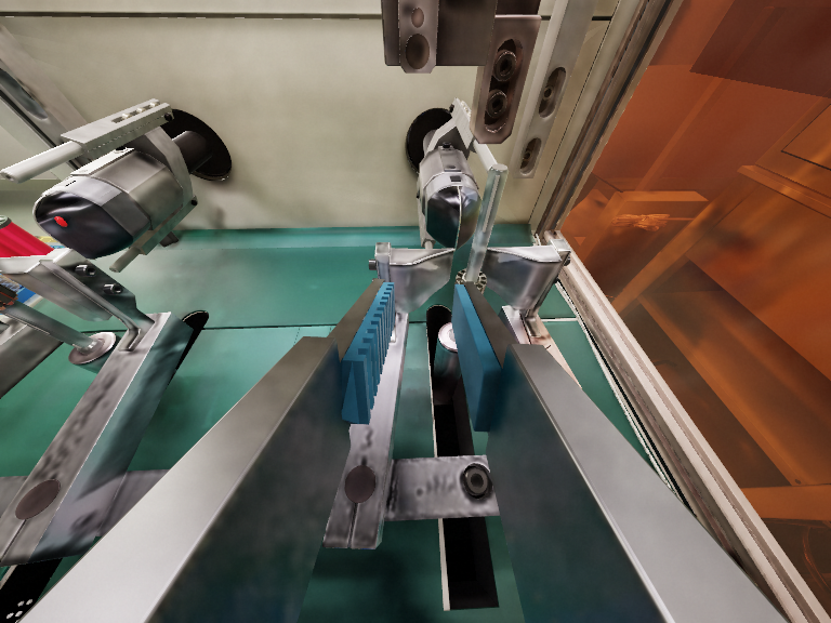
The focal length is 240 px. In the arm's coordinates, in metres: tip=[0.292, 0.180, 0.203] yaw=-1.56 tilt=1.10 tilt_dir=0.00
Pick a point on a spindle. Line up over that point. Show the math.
Spindle: at (94, 345)
Spot straight below the gripper: (417, 414)
Error right in the image ≈ -0.237 m
Error up in the image ≈ 0.022 m
Image right, in the arm's axes = (cos(yaw), sin(yaw)) = (cos(-1.56), sin(-1.56)) = (0.011, -1.000)
Image up, in the arm's axes = (-sin(yaw), cos(yaw)) = (1.000, 0.011)
Move = error right × image right + error up × image up = -0.237 × (0.011, -1.000) + 0.022 × (1.000, 0.011) = (0.019, 0.237) m
Goal = tip + move = (0.292, 0.180) + (0.019, 0.237) = (0.311, 0.417) m
Length of the move = √(0.019² + 0.237²) = 0.238 m
Already lined up (within 0.02 m)? 0.238 ≥ 0.02, so no
